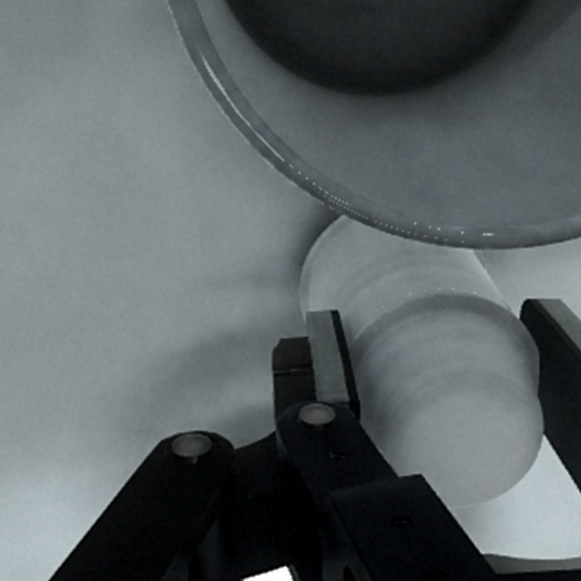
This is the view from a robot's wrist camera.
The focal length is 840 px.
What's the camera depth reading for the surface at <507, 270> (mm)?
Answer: 211
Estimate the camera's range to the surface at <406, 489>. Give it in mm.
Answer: 100
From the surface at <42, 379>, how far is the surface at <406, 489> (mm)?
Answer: 138
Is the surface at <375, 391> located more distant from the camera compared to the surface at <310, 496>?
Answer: yes
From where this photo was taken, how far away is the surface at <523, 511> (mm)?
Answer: 241
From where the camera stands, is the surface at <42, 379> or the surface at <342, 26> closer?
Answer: surface at <342, 26>
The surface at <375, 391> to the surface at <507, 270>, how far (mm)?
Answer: 77
